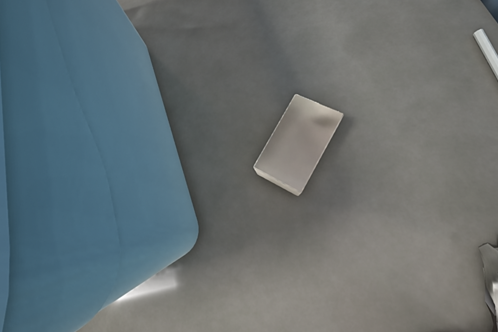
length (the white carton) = 7.5 cm
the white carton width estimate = 4.3 cm
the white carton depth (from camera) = 16.5 cm
